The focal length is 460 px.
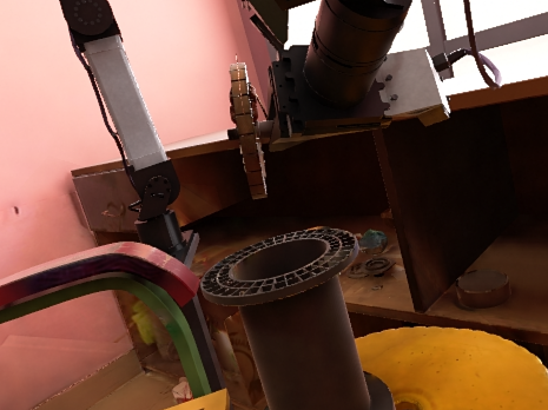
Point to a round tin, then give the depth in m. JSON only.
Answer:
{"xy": [492, 293], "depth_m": 0.674}

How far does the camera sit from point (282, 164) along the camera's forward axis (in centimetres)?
149.5

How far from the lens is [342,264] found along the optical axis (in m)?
0.415

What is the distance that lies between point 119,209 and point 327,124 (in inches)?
45.05

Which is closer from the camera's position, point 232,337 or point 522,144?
point 522,144

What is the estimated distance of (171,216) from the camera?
756 millimetres

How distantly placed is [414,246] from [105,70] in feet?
1.750

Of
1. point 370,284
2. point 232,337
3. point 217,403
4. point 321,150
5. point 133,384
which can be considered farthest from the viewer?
point 133,384

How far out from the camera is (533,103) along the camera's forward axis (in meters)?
0.894

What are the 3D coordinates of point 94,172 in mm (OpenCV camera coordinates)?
(-535, -101, 1474)

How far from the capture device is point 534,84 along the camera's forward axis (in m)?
0.486

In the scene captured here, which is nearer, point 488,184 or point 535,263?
point 535,263

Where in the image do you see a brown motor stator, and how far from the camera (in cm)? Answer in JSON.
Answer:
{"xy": [239, 97], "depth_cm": 38.1}

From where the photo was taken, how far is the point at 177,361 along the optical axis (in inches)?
65.02

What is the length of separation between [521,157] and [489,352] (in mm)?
576

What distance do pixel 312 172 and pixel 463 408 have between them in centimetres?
102.1

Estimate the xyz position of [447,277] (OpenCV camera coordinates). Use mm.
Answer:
(298, 125, 774)

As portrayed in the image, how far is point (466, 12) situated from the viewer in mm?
287

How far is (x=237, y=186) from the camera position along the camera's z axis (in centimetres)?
138.1
